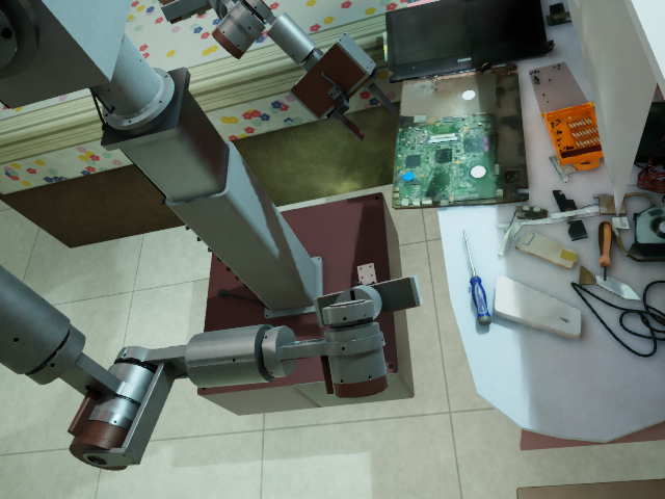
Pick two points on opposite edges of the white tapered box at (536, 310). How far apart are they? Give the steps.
Physical size ≈ 5.8 cm
Edges: (531, 326), (542, 294)
Size in the image = √((542 - 531)² + (326 - 294)²) = 34 px
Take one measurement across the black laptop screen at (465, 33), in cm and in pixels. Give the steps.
Physical size ≈ 37.1 cm
Edges: (384, 47), (543, 20)
Size in the image = √((543 - 384)² + (47 - 20)²) = 161 px
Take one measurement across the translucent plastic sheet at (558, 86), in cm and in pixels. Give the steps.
Physical size ≈ 8.6 cm
Edges: (534, 92), (576, 82)
Size in the image = √((576 - 534)² + (92 - 82)²) = 43 px
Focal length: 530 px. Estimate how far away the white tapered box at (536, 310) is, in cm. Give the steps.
Depth = focal length × physical size / size in the image = 530 × 5.8 / 34 = 90.4 cm
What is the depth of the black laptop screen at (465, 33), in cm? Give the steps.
Depth = focal length × physical size / size in the image = 530 × 37.1 / 161 = 122.1 cm
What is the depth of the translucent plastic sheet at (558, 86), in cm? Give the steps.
Depth = focal length × physical size / size in the image = 530 × 8.6 / 43 = 106.0 cm
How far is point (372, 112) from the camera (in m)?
1.72
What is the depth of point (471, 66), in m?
1.22
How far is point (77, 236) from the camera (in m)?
2.31
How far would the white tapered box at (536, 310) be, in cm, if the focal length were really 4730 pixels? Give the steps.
Depth = focal length × physical size / size in the image = 4730 × 5.8 / 34 = 806.9 cm
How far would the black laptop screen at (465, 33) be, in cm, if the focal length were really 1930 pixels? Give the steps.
Depth = focal length × physical size / size in the image = 1930 × 37.1 / 161 = 444.7 cm
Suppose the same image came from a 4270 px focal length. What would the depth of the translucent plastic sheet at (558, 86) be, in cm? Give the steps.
Depth = focal length × physical size / size in the image = 4270 × 8.6 / 43 = 854.0 cm
